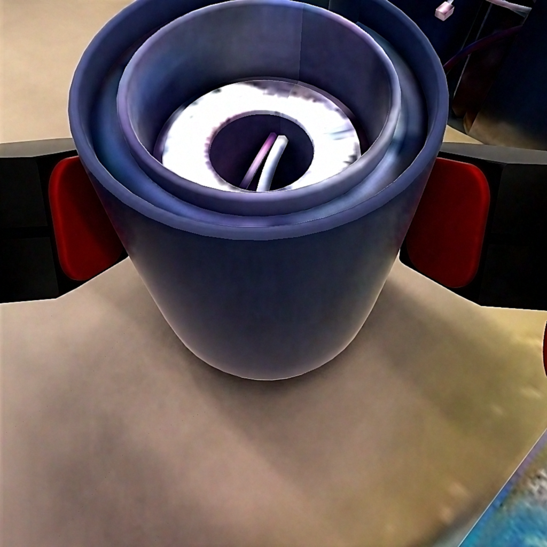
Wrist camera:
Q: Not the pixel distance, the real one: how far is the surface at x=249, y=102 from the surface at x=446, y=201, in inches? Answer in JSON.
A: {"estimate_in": 2.5}
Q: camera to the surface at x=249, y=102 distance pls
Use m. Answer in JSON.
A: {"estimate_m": 0.140}
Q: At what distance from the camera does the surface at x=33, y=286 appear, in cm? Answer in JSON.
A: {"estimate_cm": 12.7}
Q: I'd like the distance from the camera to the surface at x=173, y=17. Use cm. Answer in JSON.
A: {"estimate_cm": 13.3}
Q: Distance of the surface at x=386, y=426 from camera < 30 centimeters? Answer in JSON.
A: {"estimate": true}
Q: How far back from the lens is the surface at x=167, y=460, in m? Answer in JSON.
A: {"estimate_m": 0.184}
